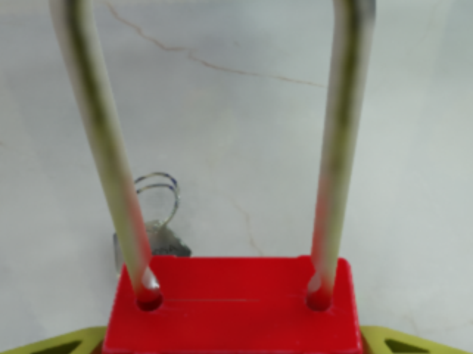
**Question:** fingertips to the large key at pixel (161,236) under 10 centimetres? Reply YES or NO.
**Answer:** YES

